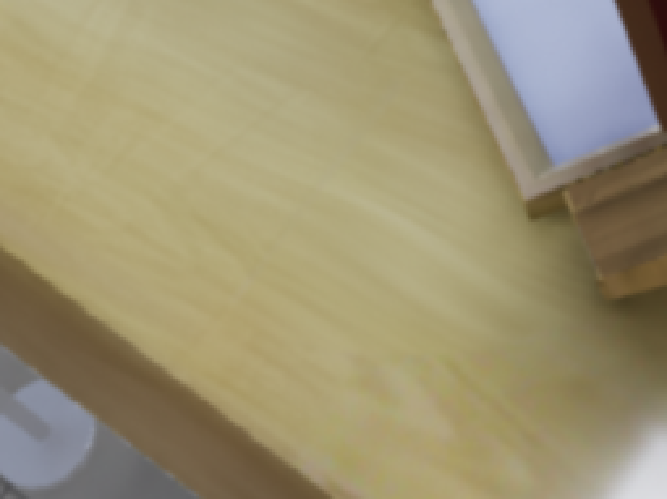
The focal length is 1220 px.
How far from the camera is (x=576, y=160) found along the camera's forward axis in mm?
551

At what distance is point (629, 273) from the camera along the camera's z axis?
0.490 meters

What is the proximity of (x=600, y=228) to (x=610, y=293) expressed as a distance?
4.2 centimetres

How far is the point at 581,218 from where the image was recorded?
492mm

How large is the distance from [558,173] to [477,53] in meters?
0.079

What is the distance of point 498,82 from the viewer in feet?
1.906

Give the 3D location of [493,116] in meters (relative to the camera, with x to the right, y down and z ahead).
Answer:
(0.071, -0.060, 0.567)

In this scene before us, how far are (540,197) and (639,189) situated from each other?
5.9 cm

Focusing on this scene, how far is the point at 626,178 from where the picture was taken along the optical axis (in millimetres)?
483

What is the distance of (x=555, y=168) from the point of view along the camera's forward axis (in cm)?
55.3

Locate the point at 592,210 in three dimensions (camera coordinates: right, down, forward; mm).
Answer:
(99, -15, 492)

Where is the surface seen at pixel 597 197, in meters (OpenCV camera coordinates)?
(0.100, -0.020, 0.484)

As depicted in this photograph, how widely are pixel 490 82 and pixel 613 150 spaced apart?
0.068 meters

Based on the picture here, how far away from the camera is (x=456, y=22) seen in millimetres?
597

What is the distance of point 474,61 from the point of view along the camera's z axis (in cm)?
58.4

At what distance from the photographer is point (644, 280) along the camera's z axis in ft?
1.562

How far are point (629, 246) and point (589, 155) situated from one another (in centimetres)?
7.3
